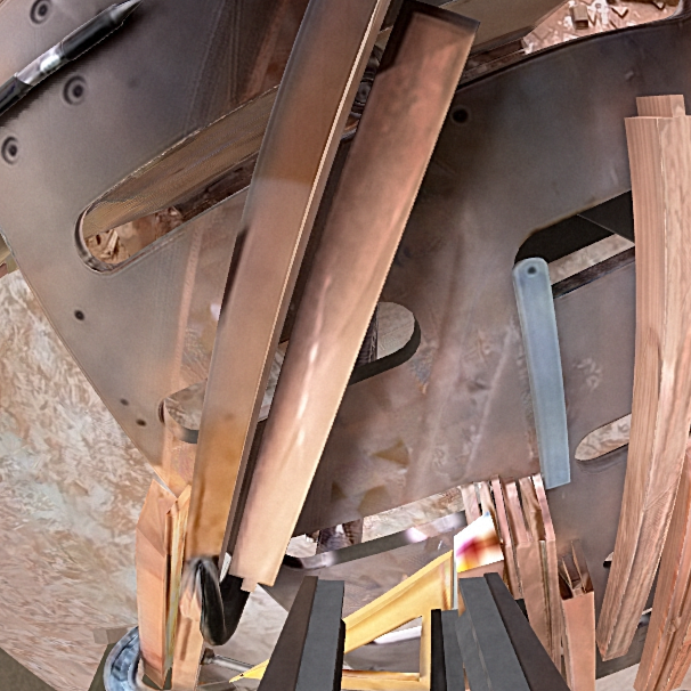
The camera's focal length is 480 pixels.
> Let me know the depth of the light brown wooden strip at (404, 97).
18.9 cm.
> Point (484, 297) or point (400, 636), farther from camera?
Point (400, 636).
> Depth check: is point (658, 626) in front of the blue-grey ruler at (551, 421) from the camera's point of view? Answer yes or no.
No.
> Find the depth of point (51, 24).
20.2 cm.
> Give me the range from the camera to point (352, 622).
21.2 cm.
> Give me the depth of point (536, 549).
29.4 cm.
